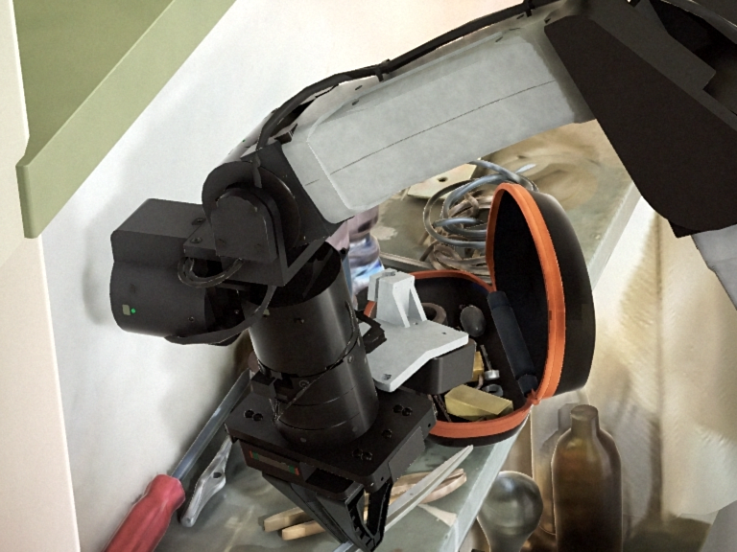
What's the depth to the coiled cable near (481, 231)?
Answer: 1.9 m.
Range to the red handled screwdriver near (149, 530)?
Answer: 1.7 m.
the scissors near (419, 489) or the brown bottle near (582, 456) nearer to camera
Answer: The scissors.
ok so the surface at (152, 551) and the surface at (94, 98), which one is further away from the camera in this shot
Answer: The surface at (152, 551).
